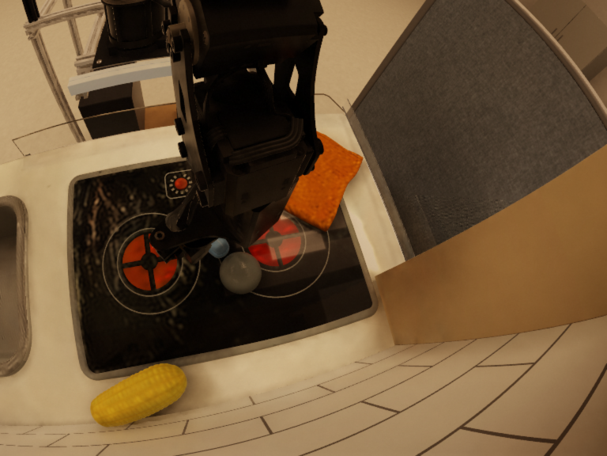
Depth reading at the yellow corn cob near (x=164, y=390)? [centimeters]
Somewhere near 17.6 centimetres.
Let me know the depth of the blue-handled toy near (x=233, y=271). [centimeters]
Somewhere near 23.4 centimetres.
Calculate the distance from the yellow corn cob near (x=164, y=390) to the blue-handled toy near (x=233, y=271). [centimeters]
Approximately 10.7 centimetres.
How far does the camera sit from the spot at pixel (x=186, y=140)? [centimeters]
Close to 10.0 centimetres.
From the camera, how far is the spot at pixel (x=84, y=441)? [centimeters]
Looks like 12.4 centimetres.
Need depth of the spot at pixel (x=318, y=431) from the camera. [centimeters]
Estimated at 11.2 centimetres.
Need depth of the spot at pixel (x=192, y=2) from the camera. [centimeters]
It's 6.1 centimetres away.
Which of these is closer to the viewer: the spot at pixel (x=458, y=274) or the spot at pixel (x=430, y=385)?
The spot at pixel (x=430, y=385) is closer to the camera.
